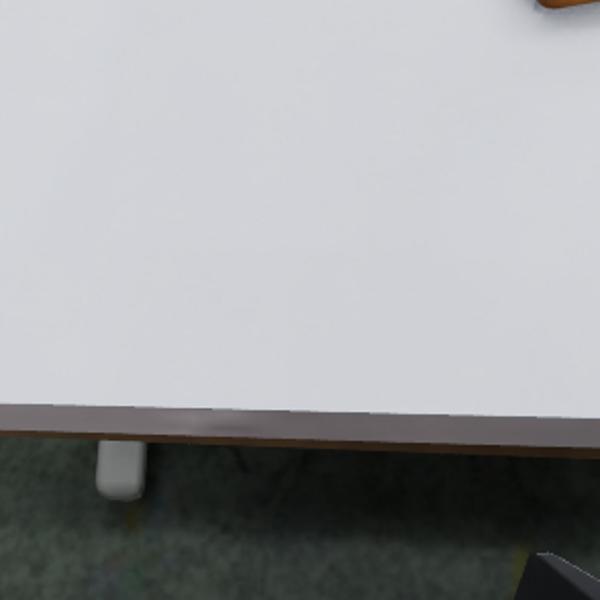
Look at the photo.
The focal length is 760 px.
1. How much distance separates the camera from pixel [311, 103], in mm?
280 millimeters
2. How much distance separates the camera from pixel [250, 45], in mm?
295 millimeters
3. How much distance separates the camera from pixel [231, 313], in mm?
234 millimeters
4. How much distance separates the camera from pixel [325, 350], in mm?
227 millimeters
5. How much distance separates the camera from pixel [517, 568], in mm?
910 millimeters
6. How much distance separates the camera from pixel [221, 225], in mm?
251 millimeters
